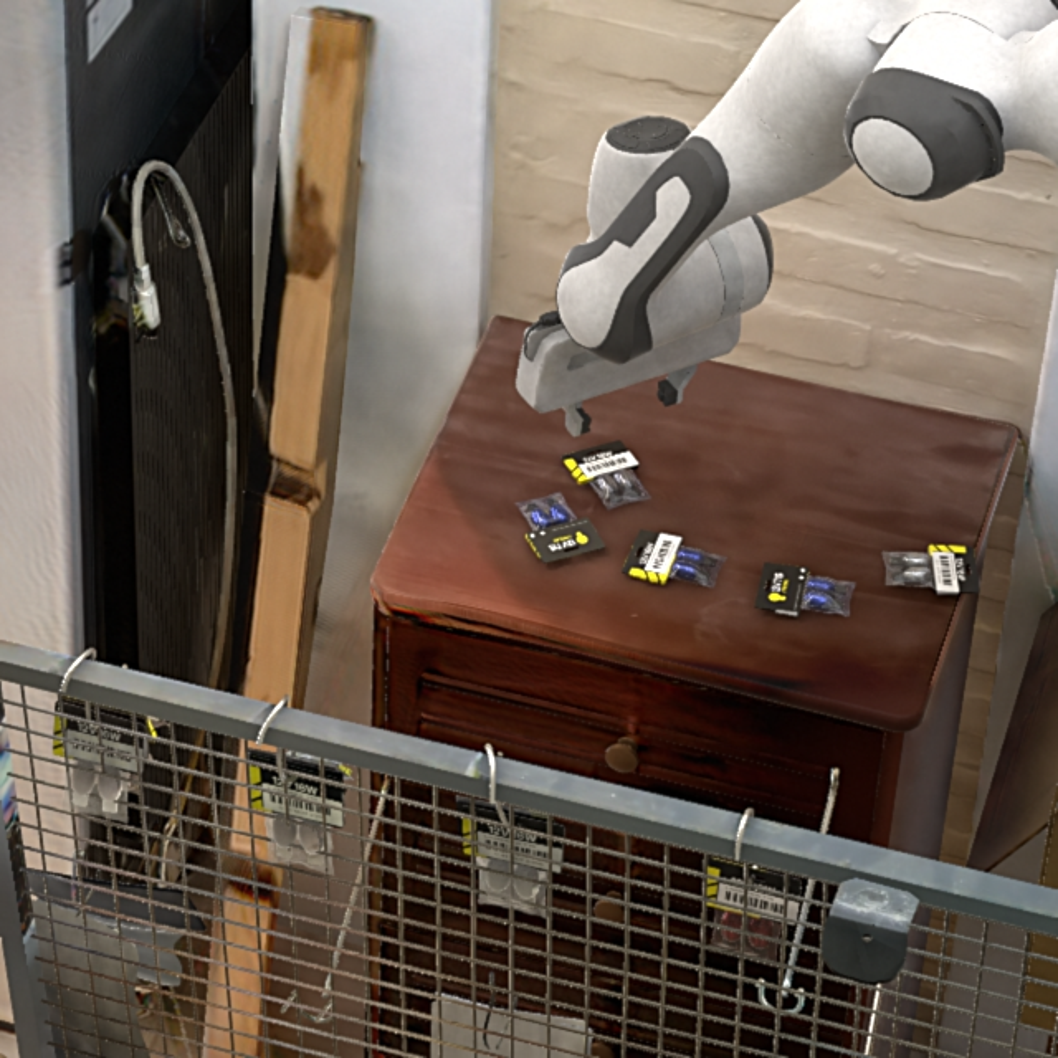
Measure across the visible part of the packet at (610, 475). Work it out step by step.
True size ≈ 5.6 cm
Endpoints: (578, 484), (637, 468)
Size in pixels = √((637 - 578)² + (484 - 468)²) = 61 px
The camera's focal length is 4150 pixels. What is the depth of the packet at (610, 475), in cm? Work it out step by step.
Distance from the camera = focal length × true size / size in pixels = 4150 × 5.6 / 61 = 381.0 cm
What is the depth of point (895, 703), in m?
3.427
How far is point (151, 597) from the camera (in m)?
3.917
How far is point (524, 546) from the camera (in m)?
3.555
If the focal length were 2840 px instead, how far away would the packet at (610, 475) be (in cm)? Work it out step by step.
Distance from the camera = focal length × true size / size in pixels = 2840 × 5.6 / 61 = 260.7 cm
